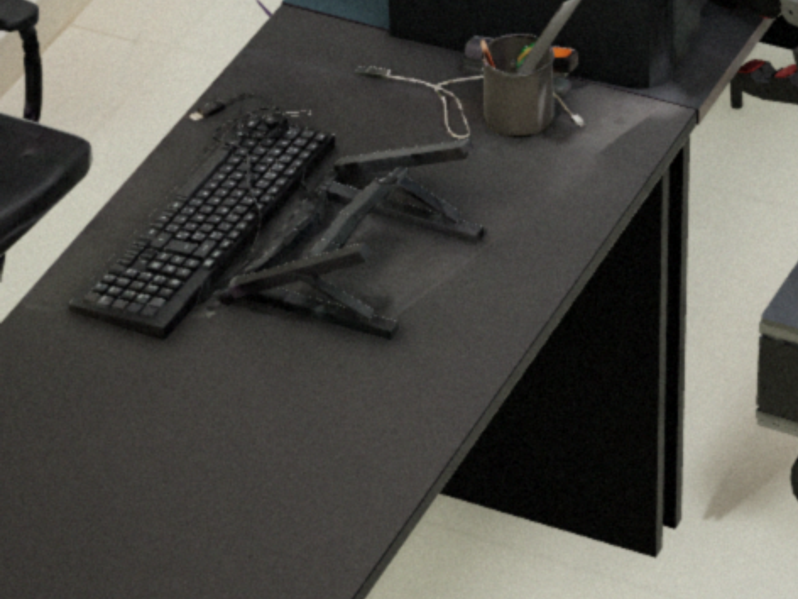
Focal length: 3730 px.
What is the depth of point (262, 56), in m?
4.811
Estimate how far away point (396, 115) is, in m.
4.706
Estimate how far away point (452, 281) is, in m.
4.439
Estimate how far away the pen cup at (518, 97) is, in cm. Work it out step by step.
Physical size ≈ 13.2 cm
Edge pixels: (518, 34), (518, 138)
Apparent size = 138 - 34 = 104 px
Distance = focal length * physical size / apparent size = 3730 * 13.2 / 104 = 473.4 cm
